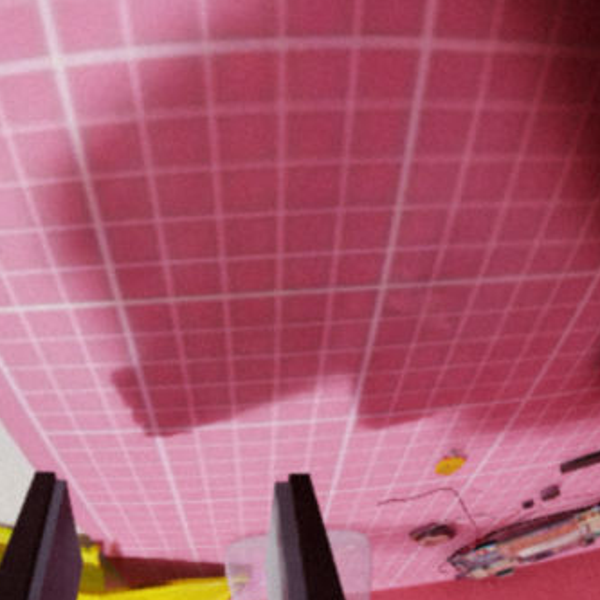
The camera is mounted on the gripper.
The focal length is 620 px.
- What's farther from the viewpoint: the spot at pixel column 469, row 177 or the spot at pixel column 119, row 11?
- The spot at pixel column 469, row 177.
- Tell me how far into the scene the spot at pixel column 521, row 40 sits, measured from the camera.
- Approximately 8.1 cm.
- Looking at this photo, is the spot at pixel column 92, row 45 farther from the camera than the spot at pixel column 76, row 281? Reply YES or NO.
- NO.
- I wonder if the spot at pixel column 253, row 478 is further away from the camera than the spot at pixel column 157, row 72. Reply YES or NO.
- YES.
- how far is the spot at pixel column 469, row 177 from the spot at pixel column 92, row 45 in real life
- Approximately 6.2 cm.
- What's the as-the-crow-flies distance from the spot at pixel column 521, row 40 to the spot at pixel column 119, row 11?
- Approximately 5.6 cm.
